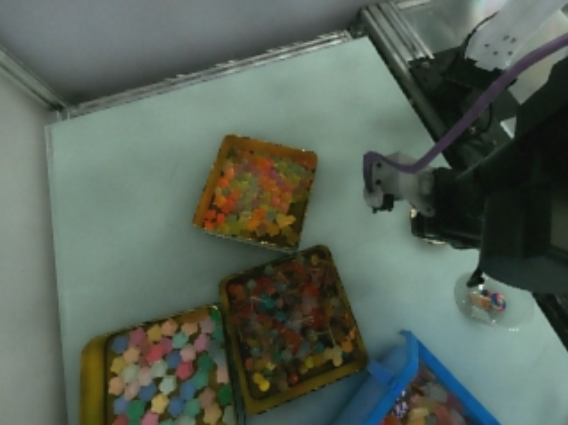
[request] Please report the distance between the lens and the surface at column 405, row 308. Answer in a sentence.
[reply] The surface at column 405, row 308 appears at a camera distance of 0.482 m.
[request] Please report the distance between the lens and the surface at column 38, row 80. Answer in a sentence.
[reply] The surface at column 38, row 80 appears at a camera distance of 0.553 m.
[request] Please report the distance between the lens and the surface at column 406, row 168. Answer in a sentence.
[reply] The surface at column 406, row 168 appears at a camera distance of 0.208 m.
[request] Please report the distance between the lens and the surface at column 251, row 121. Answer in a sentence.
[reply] The surface at column 251, row 121 appears at a camera distance of 0.564 m.
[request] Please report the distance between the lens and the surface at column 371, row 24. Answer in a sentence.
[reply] The surface at column 371, row 24 appears at a camera distance of 0.622 m.
